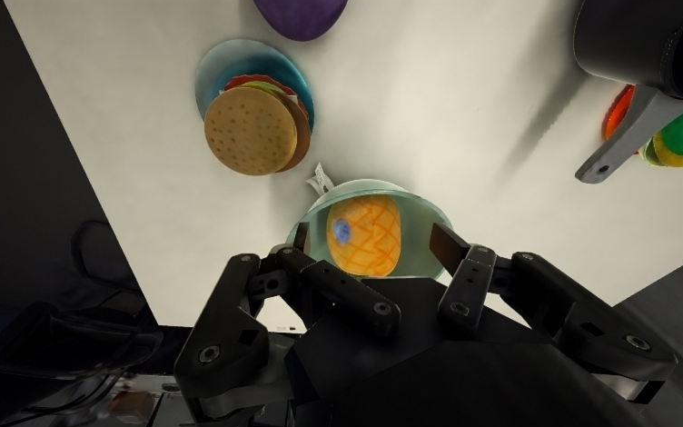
Operator: Less than 8.1cm between the lens and the toy hamburger at pixel x=252, y=141?
Robot: No.
Operator: At what distance from the camera does point x=242, y=403 appear? Give it in centimeters. Just the number.
Robot: 6.4
Operator: what is distance of point x=330, y=153 to the camera
Give it in centimeters. Just the number.
Robot: 24.9
Operator: Which object has the greater depth, point x=276, y=120 or point x=490, y=141?
Robot: point x=490, y=141
